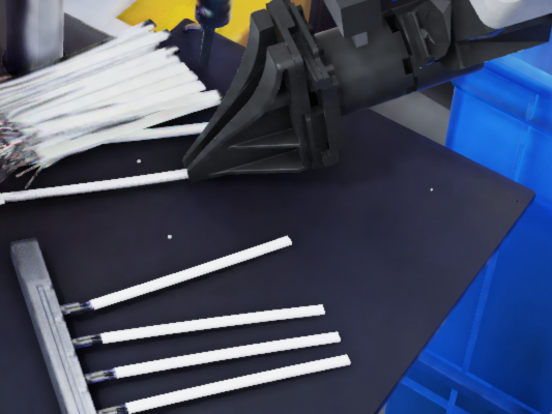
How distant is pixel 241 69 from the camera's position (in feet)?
3.546

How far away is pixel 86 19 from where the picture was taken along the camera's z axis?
1.289 metres

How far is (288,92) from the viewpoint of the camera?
1.056 meters

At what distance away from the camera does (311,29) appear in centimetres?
105.6

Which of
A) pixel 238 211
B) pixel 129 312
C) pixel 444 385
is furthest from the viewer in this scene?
pixel 444 385

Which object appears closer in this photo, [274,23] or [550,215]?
[274,23]

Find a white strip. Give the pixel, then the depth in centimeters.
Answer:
(76,188), 108.4 centimeters

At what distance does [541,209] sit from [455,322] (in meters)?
0.173

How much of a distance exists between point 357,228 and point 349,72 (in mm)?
106

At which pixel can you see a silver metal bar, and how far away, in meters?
(29, 260), 1.026 meters

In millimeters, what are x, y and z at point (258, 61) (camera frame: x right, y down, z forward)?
(-11, -94, 1067)

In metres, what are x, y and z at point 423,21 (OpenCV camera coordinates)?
(0.091, -0.115, 1.021)

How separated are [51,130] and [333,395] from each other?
0.260 metres

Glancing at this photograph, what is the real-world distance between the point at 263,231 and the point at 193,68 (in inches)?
6.51

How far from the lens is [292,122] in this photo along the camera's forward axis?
1084 mm

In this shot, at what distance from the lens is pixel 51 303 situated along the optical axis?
100.3 centimetres

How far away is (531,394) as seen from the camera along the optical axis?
1.351 metres

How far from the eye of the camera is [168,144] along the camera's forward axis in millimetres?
1132

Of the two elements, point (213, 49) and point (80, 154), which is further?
point (213, 49)
